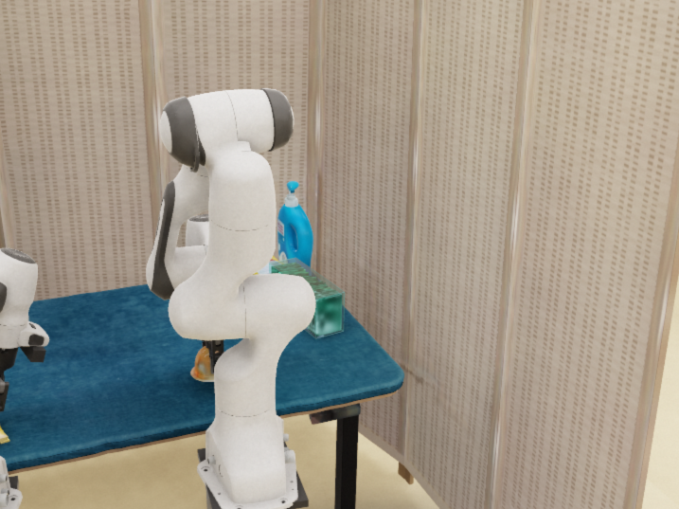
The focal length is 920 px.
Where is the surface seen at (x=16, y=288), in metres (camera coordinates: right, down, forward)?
(-0.599, 0.063, 1.711)

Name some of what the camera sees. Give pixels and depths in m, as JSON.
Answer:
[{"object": "blue detergent bottle", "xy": [298, 233], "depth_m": 2.467}]

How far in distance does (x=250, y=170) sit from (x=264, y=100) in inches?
5.04

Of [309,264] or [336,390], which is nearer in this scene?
[336,390]

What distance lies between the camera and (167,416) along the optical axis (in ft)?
6.270

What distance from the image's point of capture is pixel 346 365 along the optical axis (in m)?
2.120

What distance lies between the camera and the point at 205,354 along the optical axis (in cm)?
196.6

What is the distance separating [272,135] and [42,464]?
32.55 inches

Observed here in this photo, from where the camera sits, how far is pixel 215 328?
1574 mm

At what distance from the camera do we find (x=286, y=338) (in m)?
1.619

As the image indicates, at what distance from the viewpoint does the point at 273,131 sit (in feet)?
4.899

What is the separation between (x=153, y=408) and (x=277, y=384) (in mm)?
275

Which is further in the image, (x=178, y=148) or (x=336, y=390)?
(x=336, y=390)

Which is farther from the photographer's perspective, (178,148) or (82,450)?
(82,450)

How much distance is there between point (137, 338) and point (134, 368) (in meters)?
0.139

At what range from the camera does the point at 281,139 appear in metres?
1.511

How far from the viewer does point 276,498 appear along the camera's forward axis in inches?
64.83

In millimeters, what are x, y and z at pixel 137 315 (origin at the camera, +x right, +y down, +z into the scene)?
(-509, 153, 2327)
